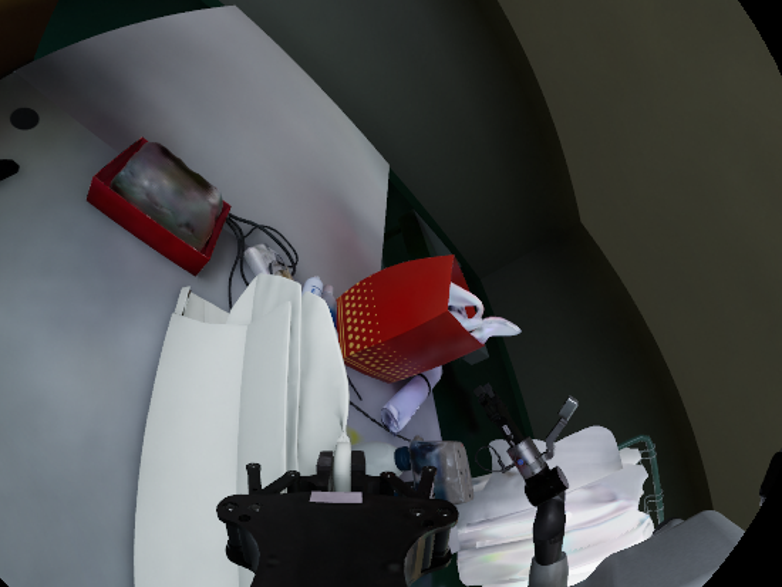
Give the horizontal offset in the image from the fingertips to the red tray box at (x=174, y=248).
Left: 254 millimetres
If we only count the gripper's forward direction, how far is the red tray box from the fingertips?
242 millimetres
